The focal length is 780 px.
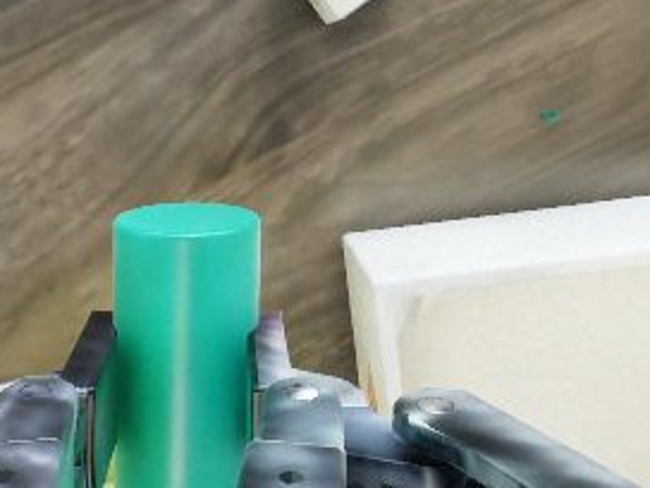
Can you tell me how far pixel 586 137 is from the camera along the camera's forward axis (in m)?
0.282

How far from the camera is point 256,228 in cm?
14.8

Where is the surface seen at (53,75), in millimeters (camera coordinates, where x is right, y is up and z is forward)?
(-93, 58, 254)

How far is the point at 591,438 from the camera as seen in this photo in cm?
30.4

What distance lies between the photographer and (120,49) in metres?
0.255

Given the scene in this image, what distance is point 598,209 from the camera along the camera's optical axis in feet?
0.910

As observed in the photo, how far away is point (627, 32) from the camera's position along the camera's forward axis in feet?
0.902

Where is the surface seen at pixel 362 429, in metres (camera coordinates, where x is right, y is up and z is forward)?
(0.005, -0.027, 0.122)

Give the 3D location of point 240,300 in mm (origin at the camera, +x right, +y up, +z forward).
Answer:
(-16, -10, 146)

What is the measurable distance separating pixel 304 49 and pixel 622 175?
4.73 inches

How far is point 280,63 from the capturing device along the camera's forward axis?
0.263 meters

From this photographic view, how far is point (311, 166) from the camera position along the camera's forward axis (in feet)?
0.894

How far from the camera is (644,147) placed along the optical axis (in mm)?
285
